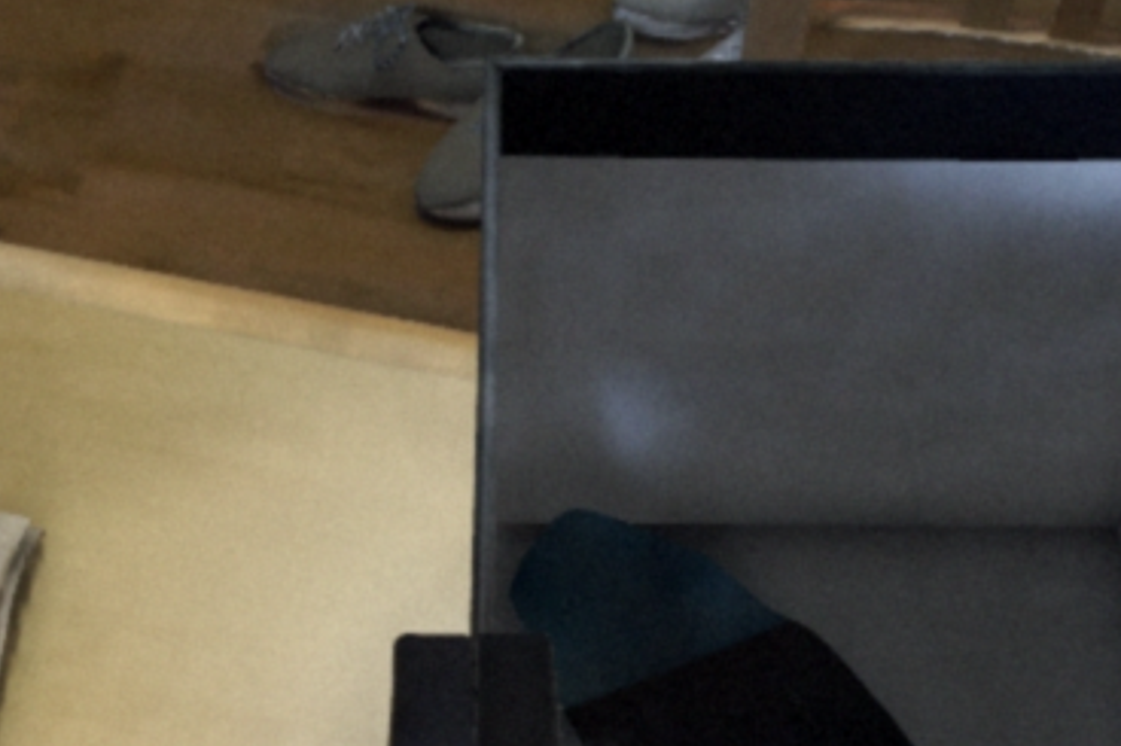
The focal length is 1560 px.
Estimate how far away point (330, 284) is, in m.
1.499
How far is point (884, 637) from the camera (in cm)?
27.5
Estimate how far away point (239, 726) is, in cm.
35.6
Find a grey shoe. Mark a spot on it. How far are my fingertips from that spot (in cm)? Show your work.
Where the fingertips would meet: pixel (475, 726), depth ≈ 15.6 cm
Grey shoe: pixel (351, 59), depth ≈ 161.0 cm
Forward = object depth − fingertip depth = 161.0 − 15.6 = 145.4 cm
Right of the fingertips ≈ -12.2 cm
Down from the fingertips ≈ -47.6 cm
Total distance = √(forward² + right² + down²) = √(145.4² + (-12.2)² + (-47.6)²) = 153.5 cm
